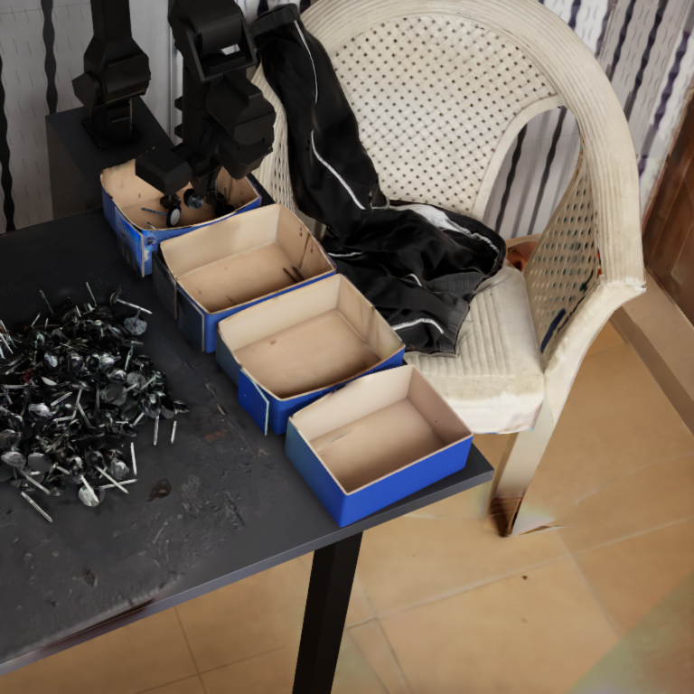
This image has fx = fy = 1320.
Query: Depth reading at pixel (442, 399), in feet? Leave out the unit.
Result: 4.9
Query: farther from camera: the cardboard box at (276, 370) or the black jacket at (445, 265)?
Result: black jacket
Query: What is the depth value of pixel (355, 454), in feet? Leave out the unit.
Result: 4.9
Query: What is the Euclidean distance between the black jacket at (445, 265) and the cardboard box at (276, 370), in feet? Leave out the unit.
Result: 2.3
